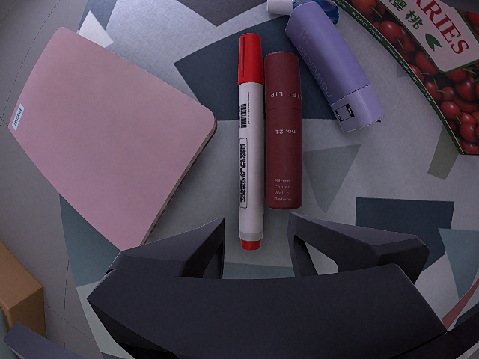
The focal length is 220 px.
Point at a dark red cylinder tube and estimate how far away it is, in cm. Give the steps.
Position in the image: (283, 191)
Opposite edges: (265, 131), (303, 130)
Size in the image = √((303 - 265)² + (131 - 130)²) = 38 px
True size ≈ 2.2 cm
Depth = focal length · true size / size in the image = 220 · 2.2 / 38 = 12.7 cm
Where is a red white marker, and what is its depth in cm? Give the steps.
Position in the image: (251, 210)
Opposite edges: (251, 82), (251, 250)
Size in the image = 250 - 82 = 168 px
True size ≈ 10.2 cm
Depth = focal length · true size / size in the image = 220 · 10.2 / 168 = 13.4 cm
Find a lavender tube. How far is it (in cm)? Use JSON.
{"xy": [334, 59], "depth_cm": 10.2}
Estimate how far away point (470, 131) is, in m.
0.109
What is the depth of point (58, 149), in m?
0.114
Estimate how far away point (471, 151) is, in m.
0.121
